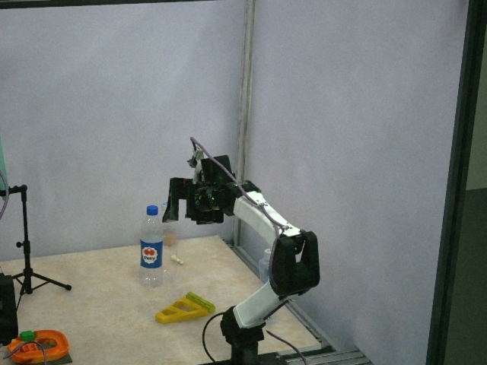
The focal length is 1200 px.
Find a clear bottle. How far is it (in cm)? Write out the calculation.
Pixel: (149, 245)
Edges: (151, 213), (151, 288)
Span in the image = 288 − 213 = 75 px
True span ≈ 21.0 cm
Distance from the camera = focal length × true span / span in the image = 1200 × 21.0 / 75 = 336.0 cm
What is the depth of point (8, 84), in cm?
315.6
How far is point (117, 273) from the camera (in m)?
3.288
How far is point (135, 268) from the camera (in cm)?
332.6
